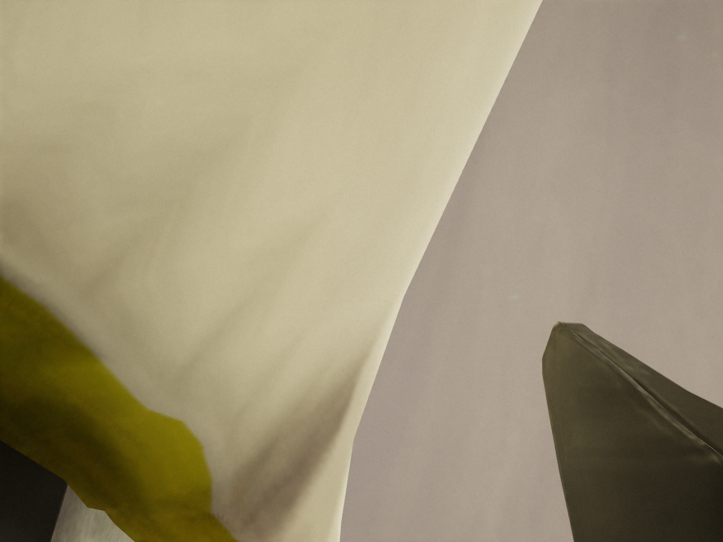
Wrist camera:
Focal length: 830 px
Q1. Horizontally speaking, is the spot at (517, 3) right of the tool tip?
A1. Yes.

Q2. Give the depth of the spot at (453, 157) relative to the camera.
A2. 12.7 centimeters.

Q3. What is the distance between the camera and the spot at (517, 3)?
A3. 10.9 centimeters.

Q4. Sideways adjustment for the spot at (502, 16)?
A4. Right: 2.4 centimeters.

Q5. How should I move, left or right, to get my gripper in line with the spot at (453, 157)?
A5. Right.

